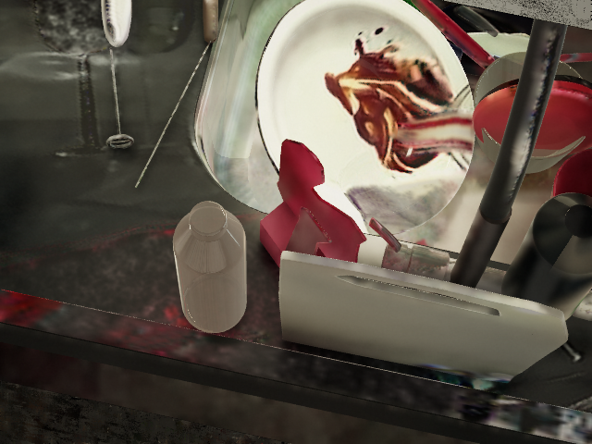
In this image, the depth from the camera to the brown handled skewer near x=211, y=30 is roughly 109.1 centimeters.
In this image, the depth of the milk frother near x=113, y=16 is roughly 107.7 centimeters.
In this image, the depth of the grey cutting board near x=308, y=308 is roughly 84.9 centimeters.
